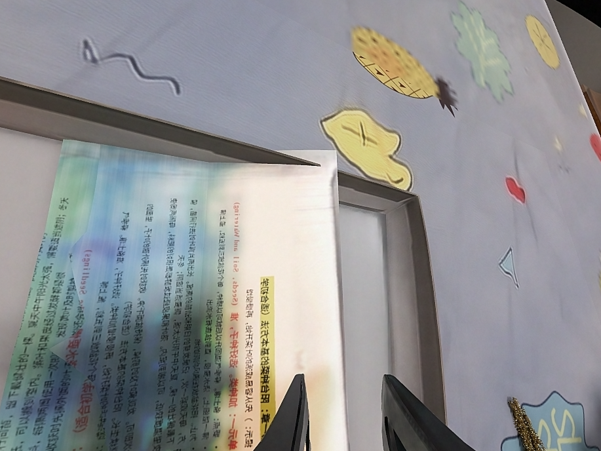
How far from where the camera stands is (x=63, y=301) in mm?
111

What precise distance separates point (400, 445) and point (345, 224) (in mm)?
125

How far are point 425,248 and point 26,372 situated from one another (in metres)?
0.201

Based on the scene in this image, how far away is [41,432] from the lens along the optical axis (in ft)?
0.324

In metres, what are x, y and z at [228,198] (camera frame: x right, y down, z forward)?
(-0.039, -0.015, 0.135)

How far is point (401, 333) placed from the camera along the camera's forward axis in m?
0.158

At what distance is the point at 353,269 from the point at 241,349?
0.089 metres

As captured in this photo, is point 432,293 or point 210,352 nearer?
point 210,352

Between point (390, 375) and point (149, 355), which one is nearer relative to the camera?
point (390, 375)

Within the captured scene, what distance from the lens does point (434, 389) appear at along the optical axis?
0.428 ft

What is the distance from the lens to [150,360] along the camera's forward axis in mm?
114

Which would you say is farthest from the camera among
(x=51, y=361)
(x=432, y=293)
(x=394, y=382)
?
(x=432, y=293)

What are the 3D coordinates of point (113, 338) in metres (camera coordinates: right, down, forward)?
(-0.084, 0.051, 0.112)

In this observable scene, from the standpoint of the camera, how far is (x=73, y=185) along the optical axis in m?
0.122

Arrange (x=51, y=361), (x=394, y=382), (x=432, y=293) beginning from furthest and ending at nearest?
(x=432, y=293) > (x=51, y=361) > (x=394, y=382)

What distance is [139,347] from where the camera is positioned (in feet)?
0.375

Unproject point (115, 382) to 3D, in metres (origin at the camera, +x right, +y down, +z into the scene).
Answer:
(-0.080, 0.068, 0.109)

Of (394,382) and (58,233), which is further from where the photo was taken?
(58,233)

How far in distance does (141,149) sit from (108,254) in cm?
5.6

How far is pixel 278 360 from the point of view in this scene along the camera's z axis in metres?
0.118

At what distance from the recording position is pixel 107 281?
11.7cm

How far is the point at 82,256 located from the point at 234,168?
3.23 inches
